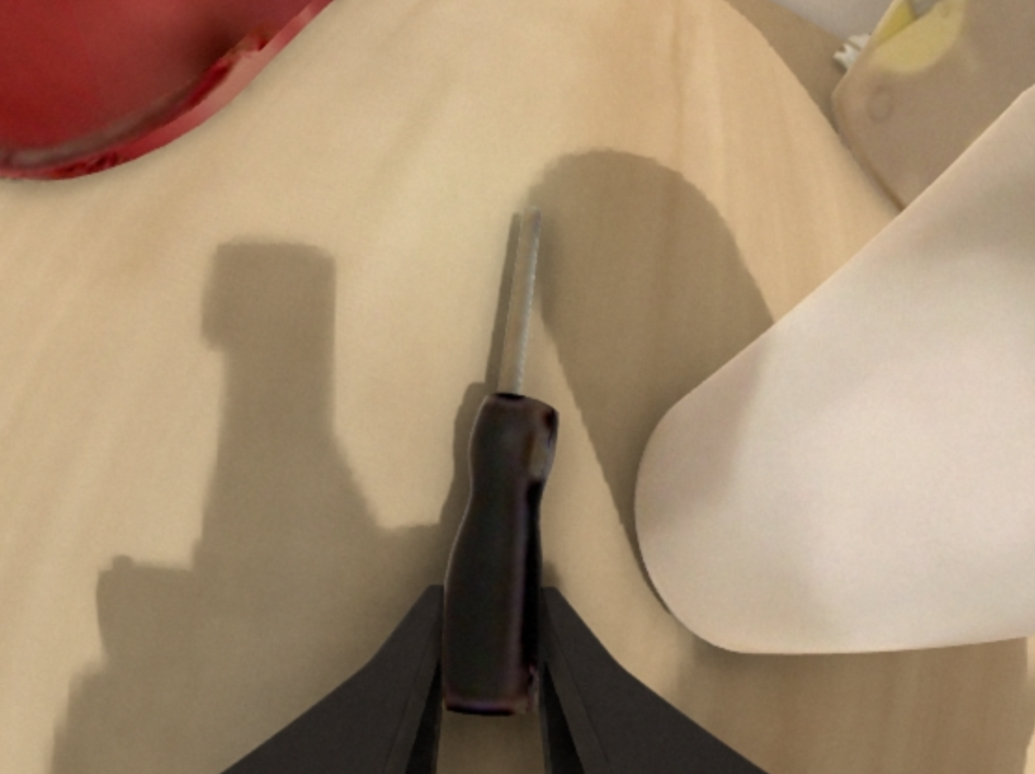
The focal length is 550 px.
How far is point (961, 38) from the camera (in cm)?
14.5
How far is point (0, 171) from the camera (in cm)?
12.2
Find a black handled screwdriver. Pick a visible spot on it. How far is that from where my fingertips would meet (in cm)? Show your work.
Where the fingertips would meet: at (491, 608), depth ≈ 10.4 cm
Black handled screwdriver: at (497, 570), depth ≈ 9.7 cm
Forward = object depth - fingertip depth = 9.7 - 10.4 = -0.7 cm
Right of the fingertips ≈ 0.1 cm
Down from the fingertips ≈ -1.1 cm
Distance = sqrt(forward^2 + right^2 + down^2) = sqrt((-0.7)^2 + 0.1^2 + (-1.1)^2) = 1.3 cm
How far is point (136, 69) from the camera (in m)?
0.128
